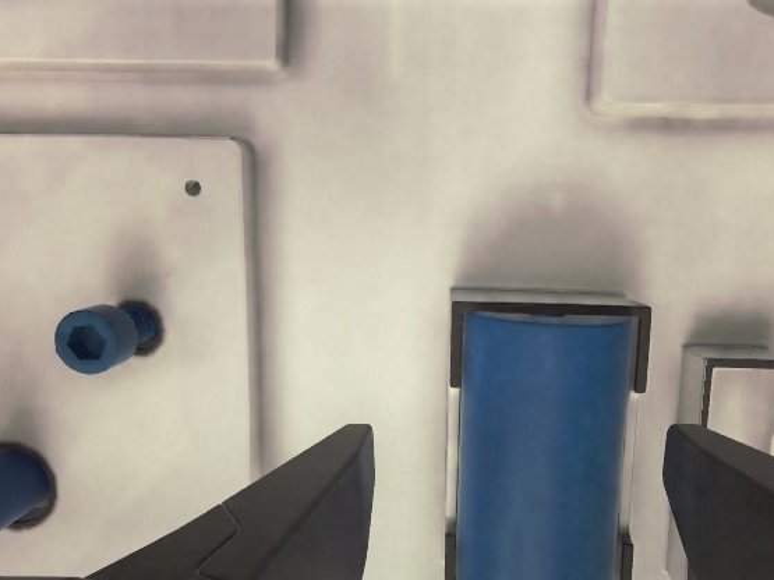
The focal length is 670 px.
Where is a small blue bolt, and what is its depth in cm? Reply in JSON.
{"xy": [112, 335], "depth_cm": 12.5}
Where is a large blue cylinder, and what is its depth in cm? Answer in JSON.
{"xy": [530, 377], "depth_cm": 11.9}
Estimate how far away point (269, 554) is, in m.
0.062
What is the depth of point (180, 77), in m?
0.144
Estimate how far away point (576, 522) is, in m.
0.123
